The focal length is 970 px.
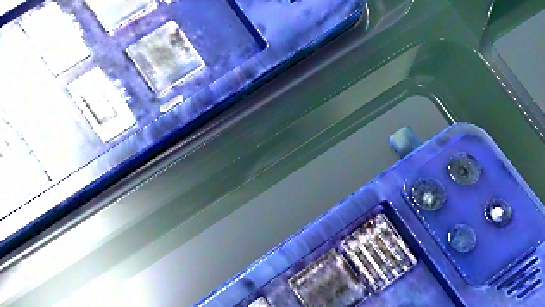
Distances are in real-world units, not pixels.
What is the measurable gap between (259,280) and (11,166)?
6.6 centimetres

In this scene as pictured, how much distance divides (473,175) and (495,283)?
0.086 feet

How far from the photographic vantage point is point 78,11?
24.4cm

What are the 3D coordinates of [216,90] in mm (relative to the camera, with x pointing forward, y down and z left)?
(238, -16, 14)

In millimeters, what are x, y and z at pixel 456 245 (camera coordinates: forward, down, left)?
(235, 22, -43)

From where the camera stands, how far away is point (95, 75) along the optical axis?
0.24 m

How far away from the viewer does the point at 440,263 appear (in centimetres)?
23.6

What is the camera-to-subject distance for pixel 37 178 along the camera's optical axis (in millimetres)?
233

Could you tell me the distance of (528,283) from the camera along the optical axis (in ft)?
0.78

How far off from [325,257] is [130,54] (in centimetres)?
7.0

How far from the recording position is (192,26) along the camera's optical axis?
0.811ft

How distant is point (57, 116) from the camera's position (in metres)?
0.24

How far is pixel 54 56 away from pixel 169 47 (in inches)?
1.15

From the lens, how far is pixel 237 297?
22.8 cm

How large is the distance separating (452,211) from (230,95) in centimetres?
6.0

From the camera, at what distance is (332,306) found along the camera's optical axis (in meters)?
0.23

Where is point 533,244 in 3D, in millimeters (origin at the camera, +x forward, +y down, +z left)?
(238, 21, -62)
